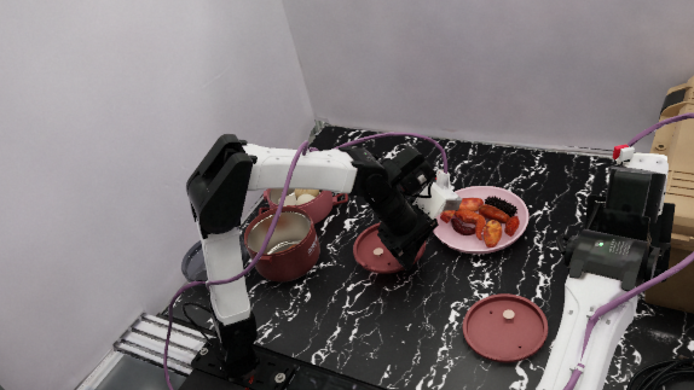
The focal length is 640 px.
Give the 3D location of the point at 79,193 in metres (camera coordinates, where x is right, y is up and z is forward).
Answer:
(-0.493, 0.002, 1.184)

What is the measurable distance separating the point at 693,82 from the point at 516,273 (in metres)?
0.494

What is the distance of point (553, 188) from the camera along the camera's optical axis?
4.500 feet

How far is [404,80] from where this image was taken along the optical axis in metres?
1.566

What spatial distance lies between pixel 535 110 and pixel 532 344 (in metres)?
0.606

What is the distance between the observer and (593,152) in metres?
1.463

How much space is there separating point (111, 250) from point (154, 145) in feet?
0.756

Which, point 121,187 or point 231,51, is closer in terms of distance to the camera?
point 121,187

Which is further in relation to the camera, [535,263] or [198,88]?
[198,88]

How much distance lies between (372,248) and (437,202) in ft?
0.679

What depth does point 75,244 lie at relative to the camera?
1.191 metres

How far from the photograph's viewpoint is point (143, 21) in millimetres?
1263

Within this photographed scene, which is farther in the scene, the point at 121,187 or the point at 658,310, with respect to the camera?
the point at 121,187

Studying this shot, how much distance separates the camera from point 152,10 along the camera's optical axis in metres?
1.278

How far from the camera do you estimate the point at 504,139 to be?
1.558m

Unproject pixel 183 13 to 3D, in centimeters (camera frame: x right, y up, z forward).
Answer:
(-34.3, 38.0, 134.5)

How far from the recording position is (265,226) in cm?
136.8
